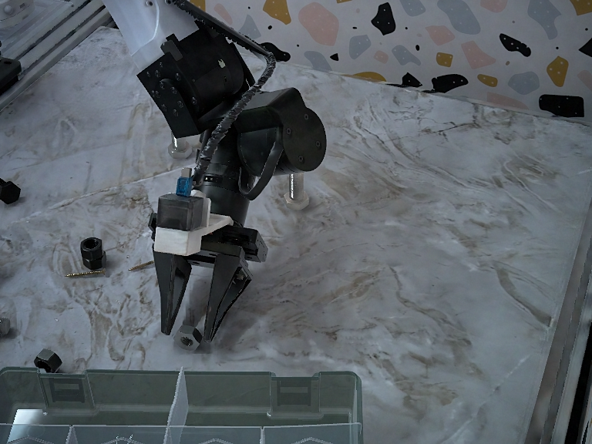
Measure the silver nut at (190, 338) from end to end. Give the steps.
Actual size ≈ 2.3 cm
Edge pixels: (176, 332), (199, 343)
Apparent size = √((199 − 176)² + (343 − 332)²) = 25 px
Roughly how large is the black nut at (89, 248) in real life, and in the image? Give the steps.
Actual size ≈ 2.2 cm
Edge pixels: (80, 248), (103, 248)
Apparent size = 103 − 80 = 23 px
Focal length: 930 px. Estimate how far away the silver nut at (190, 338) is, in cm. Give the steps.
Distance = focal length × actual size ÷ apparent size = 930 × 2.3 ÷ 25 = 85.6 cm
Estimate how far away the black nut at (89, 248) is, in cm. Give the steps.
Distance = focal length × actual size ÷ apparent size = 930 × 2.2 ÷ 23 = 89.0 cm
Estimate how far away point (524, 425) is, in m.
0.778
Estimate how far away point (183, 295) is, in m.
0.872
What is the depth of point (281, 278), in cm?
91.5
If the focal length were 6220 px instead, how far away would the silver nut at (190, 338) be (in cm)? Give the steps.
Distance = focal length × actual size ÷ apparent size = 6220 × 2.3 ÷ 25 = 572.2 cm
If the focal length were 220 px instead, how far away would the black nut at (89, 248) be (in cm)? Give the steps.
Distance = focal length × actual size ÷ apparent size = 220 × 2.2 ÷ 23 = 21.0 cm
